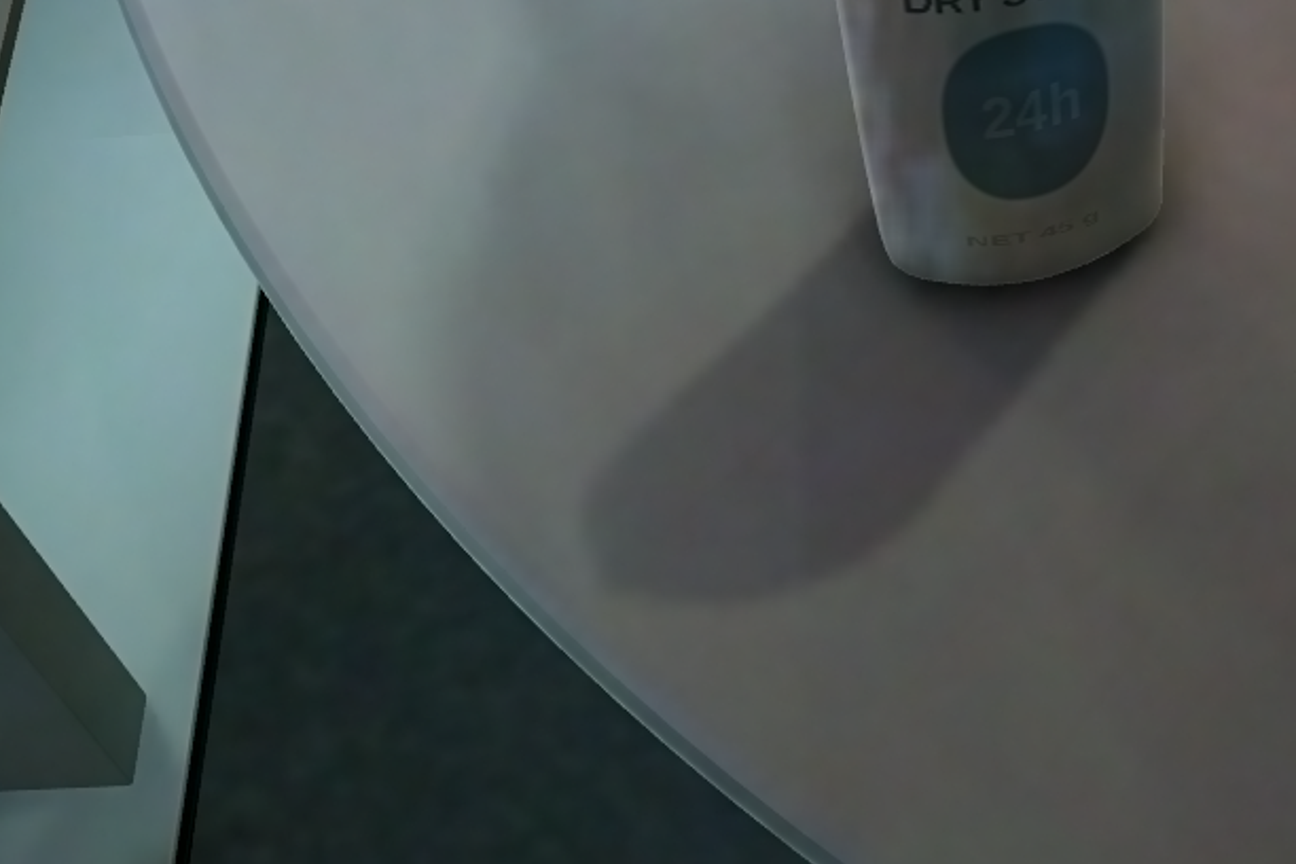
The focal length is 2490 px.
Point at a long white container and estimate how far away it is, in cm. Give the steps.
Location: (1070, 111)
Edges: (855, 115), (1164, 74)
Span in the image = √((1164 − 855)² + (115 − 74)²) = 312 px
Physical span ≈ 4.5 cm
Distance from the camera = focal length × physical span ÷ span in the image = 2490 × 4.5 ÷ 312 = 35.9 cm
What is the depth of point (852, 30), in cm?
34.1
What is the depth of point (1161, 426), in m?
0.366
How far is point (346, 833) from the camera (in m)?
1.475
